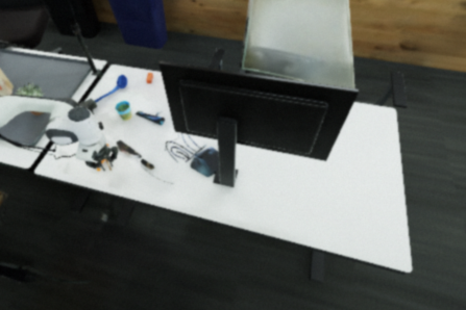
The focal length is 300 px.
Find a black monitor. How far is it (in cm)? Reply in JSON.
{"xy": [212, 98], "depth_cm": 88.5}
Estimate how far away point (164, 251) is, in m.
1.833
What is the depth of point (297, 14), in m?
1.664
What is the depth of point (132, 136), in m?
1.433
